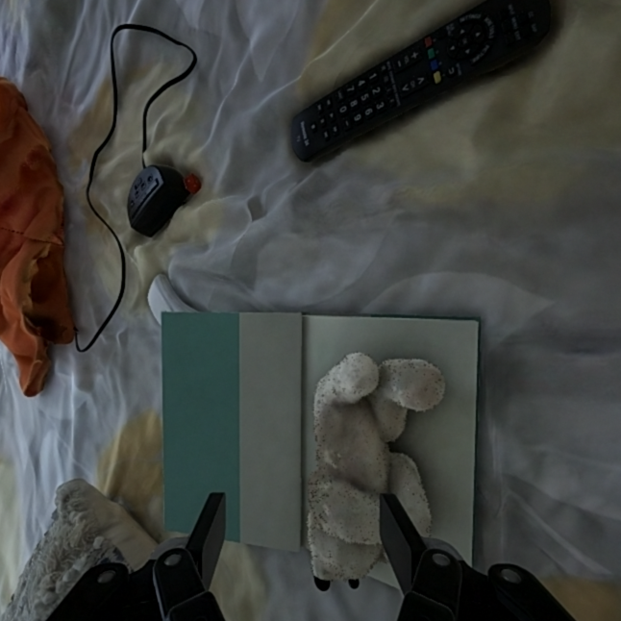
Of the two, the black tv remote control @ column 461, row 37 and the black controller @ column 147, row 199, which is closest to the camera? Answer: The black tv remote control is nearer the lens.
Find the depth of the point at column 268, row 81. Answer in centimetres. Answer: Somewhere near 36cm.
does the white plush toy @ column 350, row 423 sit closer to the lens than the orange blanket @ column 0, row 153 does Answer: Yes
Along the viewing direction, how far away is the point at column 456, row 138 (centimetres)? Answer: That's 27cm.
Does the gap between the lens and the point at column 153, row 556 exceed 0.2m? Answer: No
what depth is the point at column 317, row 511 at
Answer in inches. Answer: It's roughly 9in from the lens.
